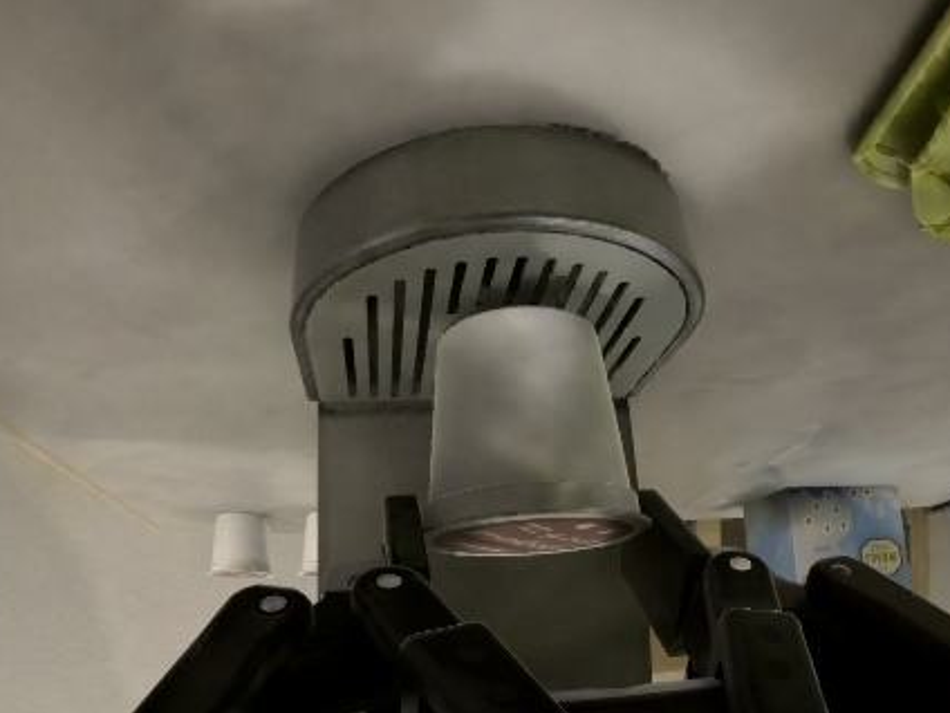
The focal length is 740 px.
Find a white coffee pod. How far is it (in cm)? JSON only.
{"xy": [245, 536], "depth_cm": 52.5}
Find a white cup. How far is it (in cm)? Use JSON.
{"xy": [489, 460], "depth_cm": 13.8}
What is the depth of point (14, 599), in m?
0.73
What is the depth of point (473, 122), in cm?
14.9
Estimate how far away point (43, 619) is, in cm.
72.3
